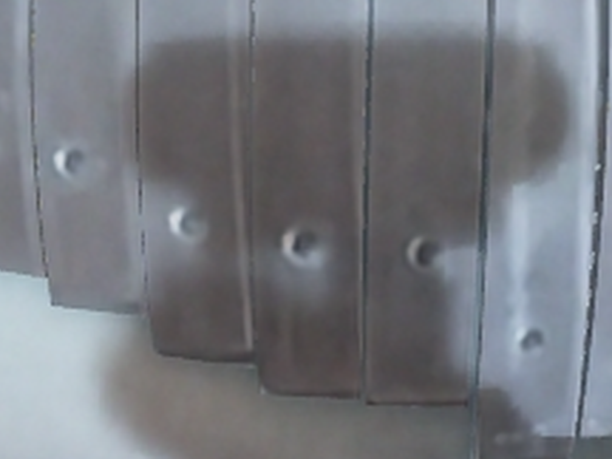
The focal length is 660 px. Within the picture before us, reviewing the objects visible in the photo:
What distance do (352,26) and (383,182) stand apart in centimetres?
4.0

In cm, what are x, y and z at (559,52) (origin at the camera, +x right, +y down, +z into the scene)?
(6.4, -4.5, 15.4)

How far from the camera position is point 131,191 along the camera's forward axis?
0.570 feet

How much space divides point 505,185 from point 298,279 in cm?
6.0

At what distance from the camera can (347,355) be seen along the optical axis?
0.586ft

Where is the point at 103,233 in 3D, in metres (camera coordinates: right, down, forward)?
(-0.056, 0.002, 0.177)

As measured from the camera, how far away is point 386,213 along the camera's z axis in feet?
0.553

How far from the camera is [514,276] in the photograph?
16.9cm

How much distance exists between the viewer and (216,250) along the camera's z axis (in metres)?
0.175

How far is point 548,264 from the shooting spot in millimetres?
167

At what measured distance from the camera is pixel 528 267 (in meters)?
0.168

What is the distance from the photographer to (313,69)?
0.162 meters

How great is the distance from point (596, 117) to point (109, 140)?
0.129m

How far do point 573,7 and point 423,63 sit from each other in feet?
0.138
